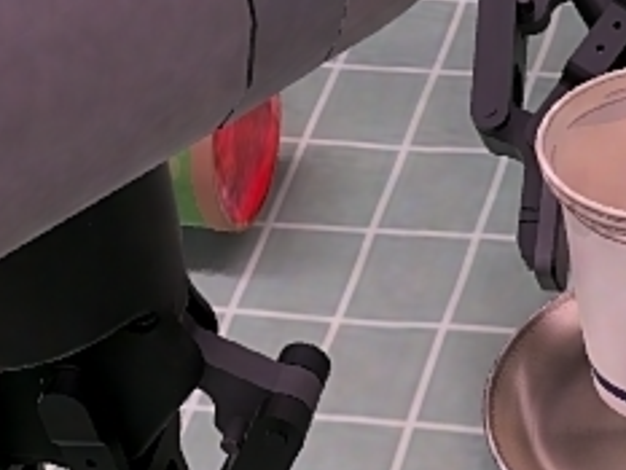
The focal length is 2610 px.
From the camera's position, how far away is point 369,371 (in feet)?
2.866

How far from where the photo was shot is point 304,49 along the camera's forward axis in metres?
0.409

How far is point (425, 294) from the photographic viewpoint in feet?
2.952

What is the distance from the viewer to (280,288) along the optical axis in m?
0.914

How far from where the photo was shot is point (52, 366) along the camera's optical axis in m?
0.576

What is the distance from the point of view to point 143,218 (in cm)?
54.4

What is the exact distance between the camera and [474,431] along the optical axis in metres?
0.845

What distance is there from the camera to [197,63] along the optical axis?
0.389 metres

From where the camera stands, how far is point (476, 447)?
0.839m

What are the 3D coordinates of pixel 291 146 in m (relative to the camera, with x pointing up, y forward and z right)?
(0.033, 0.975, -0.008)
